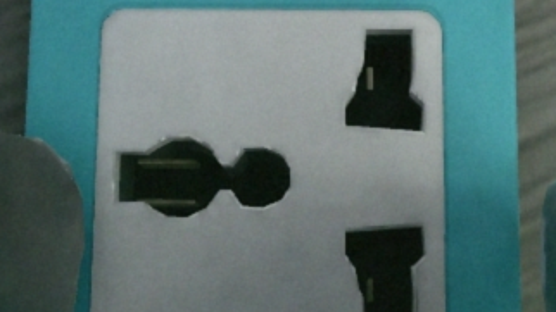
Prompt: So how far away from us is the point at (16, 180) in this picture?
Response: About 8.3 cm

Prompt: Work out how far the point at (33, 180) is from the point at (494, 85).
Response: About 4.9 cm

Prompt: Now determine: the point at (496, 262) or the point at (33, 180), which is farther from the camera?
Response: The point at (496, 262)

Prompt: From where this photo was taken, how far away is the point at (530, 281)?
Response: About 14.3 cm

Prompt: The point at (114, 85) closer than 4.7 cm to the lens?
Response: No

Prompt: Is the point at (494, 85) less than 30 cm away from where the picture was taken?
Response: Yes

